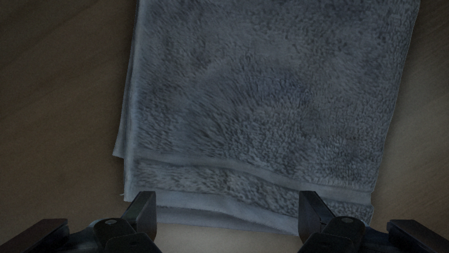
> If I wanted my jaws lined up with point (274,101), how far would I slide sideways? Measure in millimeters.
Laterally, point (274,101) lies away from the gripper tips by 30 mm right.
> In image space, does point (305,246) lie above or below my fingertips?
Point (305,246) appears below the fingertips in the picture.
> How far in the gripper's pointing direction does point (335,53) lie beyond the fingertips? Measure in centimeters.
The along-axis distance from the fingertips to point (335,53) works out to 5.6 cm.
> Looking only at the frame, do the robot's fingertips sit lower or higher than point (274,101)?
The robot's fingertips are lower in the frame.
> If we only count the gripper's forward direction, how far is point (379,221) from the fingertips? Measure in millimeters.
Measured along the approach axis, the fingertips are short of point (379,221) by 75 mm.
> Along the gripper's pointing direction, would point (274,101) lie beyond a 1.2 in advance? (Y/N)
Y
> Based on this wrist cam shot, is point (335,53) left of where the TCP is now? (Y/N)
N
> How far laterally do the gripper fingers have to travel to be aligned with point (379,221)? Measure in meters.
The sideways correction needed to align the end effector with point (379,221) is 0.110 m right.
